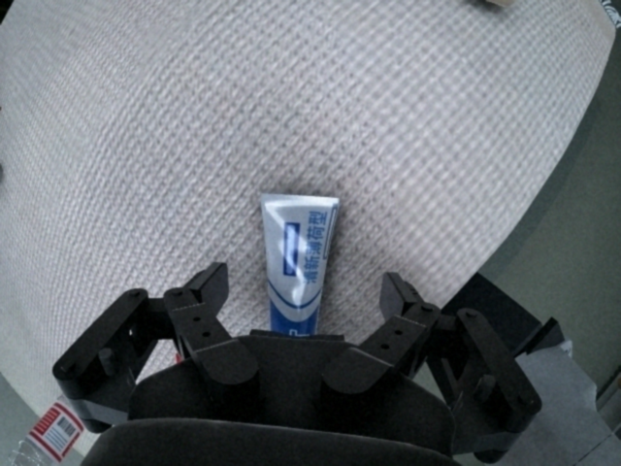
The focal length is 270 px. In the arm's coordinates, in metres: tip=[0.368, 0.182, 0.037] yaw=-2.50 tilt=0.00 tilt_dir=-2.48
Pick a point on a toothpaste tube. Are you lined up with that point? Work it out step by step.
Toothpaste tube: at (291, 231)
Going straight down, the gripper lands at: (305, 267)
Offset right in the image ≈ -0.010 m
Offset up in the image ≈ 0.021 m
Image right, in the arm's axes = (cos(yaw), sin(yaw)) = (cos(-2.50), sin(-2.50)) = (-0.801, -0.598)
Image up, in the arm's axes = (-sin(yaw), cos(yaw)) = (0.598, -0.801)
Move = offset right * image right + offset up * image up = -0.010 * (-0.801, -0.598) + 0.021 * (0.598, -0.801) = (0.021, -0.011) m
Target = tip + move = (0.368, 0.182) + (0.021, -0.011) = (0.389, 0.171) m
Length of the move = sqrt(0.021^2 + (-0.011)^2) = 0.024 m
Lined up (within 0.02 m)? 0.024 >= 0.02, so no
